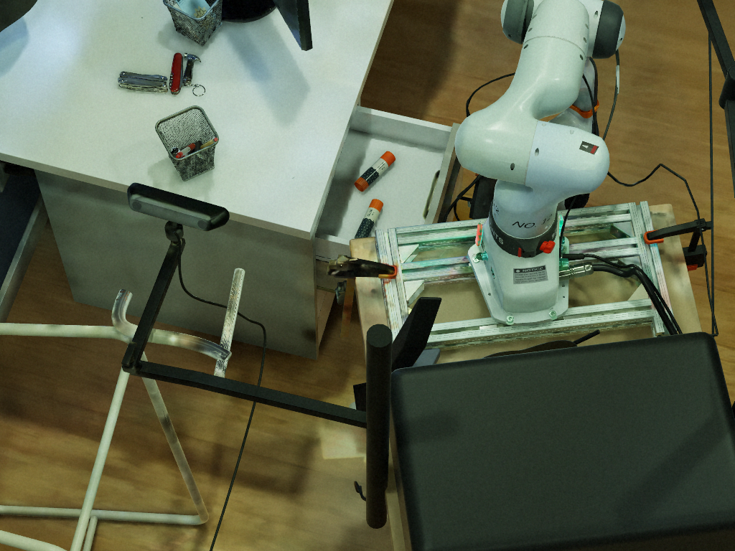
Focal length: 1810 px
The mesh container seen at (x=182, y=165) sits 3.5 m from the camera.
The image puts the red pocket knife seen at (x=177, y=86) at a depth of 3.6 m.
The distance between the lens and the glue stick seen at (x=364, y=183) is 3.7 m.
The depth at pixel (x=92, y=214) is 3.7 m.
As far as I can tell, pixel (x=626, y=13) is 4.6 m from the camera.
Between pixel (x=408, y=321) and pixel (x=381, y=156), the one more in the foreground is pixel (x=408, y=321).
